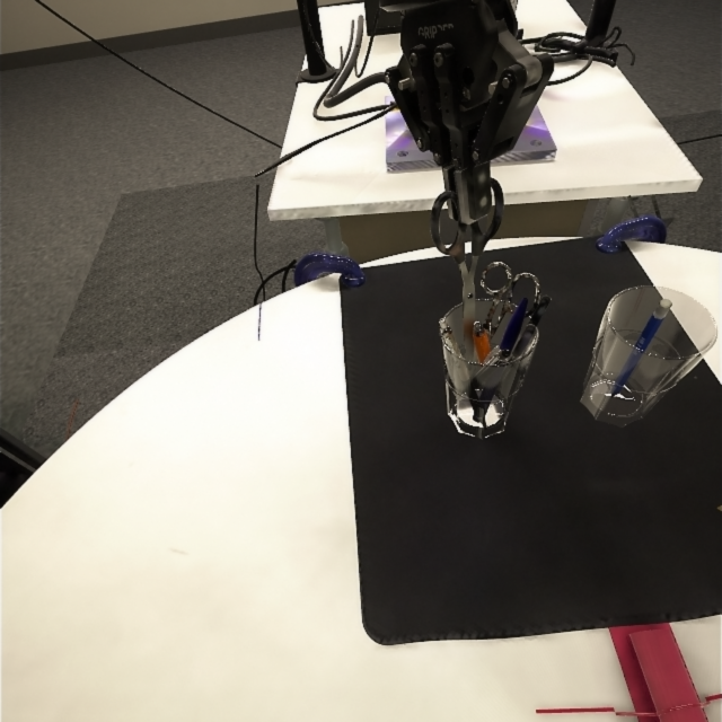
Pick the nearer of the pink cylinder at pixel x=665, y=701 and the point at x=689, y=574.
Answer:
the pink cylinder at pixel x=665, y=701
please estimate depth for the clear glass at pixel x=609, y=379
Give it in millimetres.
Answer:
392 mm
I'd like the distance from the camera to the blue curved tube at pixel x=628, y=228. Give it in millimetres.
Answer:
569 mm
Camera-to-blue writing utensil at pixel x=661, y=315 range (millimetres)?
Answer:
304 mm
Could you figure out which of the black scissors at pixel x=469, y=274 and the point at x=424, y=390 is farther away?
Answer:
the point at x=424, y=390
